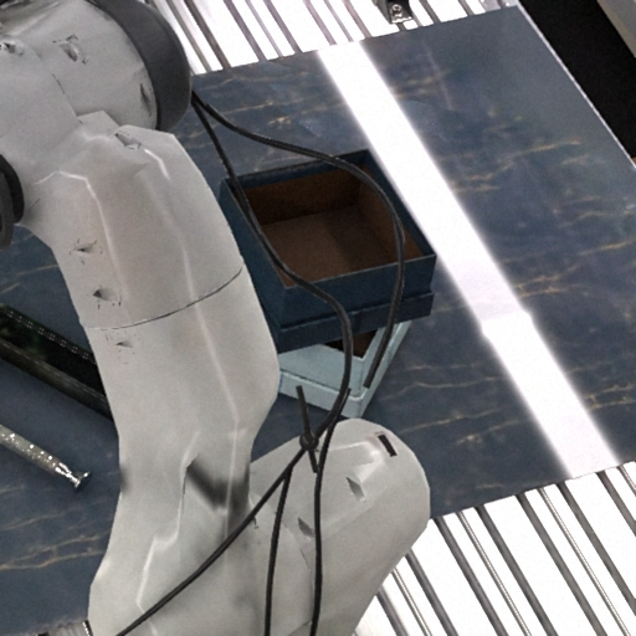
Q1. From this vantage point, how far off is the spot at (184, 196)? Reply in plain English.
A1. The spot at (184, 196) has a depth from the camera of 1.46 m.

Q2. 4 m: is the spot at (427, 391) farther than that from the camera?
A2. No.

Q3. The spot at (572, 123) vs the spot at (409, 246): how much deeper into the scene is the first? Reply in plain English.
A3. How much farther the spot at (572, 123) is than the spot at (409, 246) from the camera: 0.32 m.

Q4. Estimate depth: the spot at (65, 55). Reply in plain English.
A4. The spot at (65, 55) lies at roughly 1.50 m from the camera.

